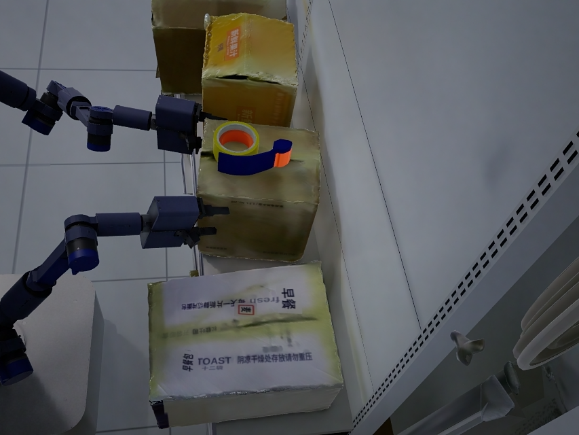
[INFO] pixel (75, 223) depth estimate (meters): 1.17
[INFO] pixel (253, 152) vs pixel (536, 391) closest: pixel (536, 391)
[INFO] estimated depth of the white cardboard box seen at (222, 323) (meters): 1.26
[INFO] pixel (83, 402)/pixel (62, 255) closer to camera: pixel (62, 255)
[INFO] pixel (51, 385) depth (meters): 1.95
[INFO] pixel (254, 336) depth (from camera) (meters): 1.25
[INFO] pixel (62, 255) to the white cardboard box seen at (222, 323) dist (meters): 0.34
